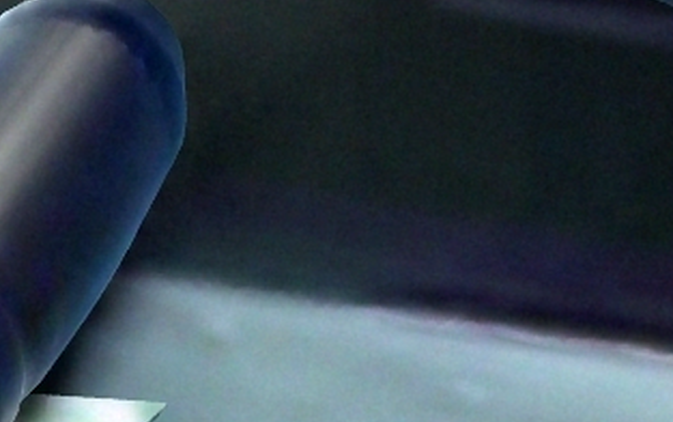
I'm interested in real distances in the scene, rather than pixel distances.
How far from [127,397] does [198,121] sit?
6.3cm

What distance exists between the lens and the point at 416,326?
1.764 feet

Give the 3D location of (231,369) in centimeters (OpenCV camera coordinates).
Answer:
(-1.2, 1.8, 52.6)

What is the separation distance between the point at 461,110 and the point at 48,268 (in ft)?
0.31

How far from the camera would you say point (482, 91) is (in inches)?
23.11

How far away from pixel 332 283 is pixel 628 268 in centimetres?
3.6

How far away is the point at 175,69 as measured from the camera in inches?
21.44

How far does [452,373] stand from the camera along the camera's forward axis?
0.53m

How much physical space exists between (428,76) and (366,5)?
0.02 meters

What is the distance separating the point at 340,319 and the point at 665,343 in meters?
0.04

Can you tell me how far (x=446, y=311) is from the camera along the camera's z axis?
541 mm

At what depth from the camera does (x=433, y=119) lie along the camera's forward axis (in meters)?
0.58

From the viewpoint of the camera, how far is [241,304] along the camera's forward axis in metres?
0.54

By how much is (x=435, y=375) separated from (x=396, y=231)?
3.1 centimetres

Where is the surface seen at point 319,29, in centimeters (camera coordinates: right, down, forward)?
(-0.2, -2.3, 59.7)

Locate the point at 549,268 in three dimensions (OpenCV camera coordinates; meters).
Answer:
(0.025, 0.007, 0.551)

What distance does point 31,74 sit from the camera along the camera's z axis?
1.722ft

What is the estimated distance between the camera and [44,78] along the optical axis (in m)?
0.53
